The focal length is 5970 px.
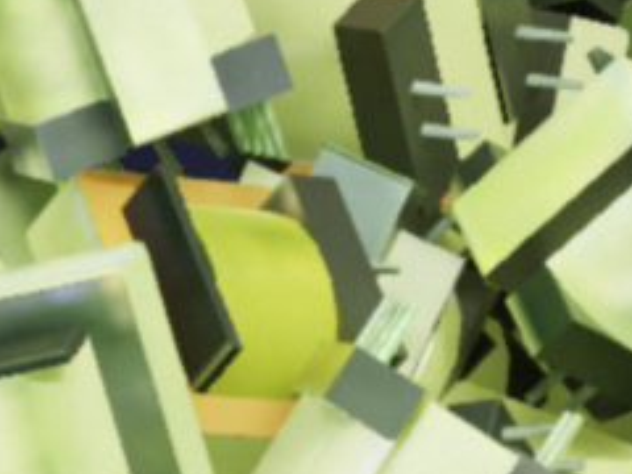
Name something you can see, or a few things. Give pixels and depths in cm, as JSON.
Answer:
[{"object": "loose component", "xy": [146, 30], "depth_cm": 43.8}]

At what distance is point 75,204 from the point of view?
0.44 meters

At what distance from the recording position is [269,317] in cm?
43.6

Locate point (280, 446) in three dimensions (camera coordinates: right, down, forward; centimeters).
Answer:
(-0.3, 1.5, 42.4)

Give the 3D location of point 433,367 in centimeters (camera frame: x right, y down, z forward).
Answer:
(0.9, 1.0, 45.7)

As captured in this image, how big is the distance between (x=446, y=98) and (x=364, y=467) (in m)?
0.05

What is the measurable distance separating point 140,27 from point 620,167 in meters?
0.04

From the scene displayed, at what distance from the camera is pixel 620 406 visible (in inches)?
18.63

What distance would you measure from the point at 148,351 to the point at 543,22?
73 mm

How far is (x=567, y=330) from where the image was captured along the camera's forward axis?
0.45 metres

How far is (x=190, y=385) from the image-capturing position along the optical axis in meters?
0.43

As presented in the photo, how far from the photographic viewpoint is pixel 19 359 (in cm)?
40.8

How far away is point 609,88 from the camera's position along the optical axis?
1.466 feet

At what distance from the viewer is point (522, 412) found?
1.530 feet
